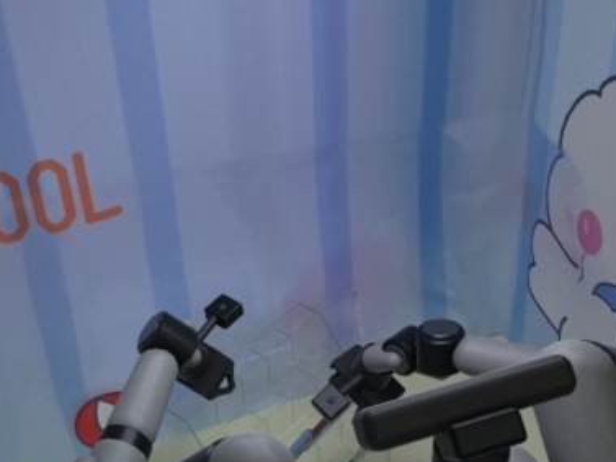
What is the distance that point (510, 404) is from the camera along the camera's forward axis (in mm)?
760

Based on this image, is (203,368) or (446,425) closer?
(446,425)

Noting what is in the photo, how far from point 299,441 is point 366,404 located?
14.4cm

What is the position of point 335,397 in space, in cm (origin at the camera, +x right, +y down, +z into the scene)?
(4.0, 23.8, 137.8)

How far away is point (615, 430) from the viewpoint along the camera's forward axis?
2.907 ft

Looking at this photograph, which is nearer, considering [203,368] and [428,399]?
[428,399]

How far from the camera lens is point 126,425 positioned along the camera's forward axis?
110.0 cm

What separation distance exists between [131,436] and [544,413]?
0.460 meters

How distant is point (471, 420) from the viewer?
74.5 cm

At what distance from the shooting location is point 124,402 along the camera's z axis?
1123 millimetres

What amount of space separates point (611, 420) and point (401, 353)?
1.543 ft

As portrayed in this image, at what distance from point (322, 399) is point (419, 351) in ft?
0.532

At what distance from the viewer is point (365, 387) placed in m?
1.419

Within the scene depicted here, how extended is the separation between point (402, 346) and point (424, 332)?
0.045 m

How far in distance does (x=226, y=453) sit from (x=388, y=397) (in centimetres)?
64.4

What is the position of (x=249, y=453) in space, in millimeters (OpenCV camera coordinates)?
(-49, 188, 807)

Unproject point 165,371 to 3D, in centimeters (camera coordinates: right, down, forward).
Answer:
(-17.3, 17.2, 116.6)

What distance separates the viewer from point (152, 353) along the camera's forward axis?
3.861 feet

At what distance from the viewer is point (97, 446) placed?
1.084 m

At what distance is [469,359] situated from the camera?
1275 mm
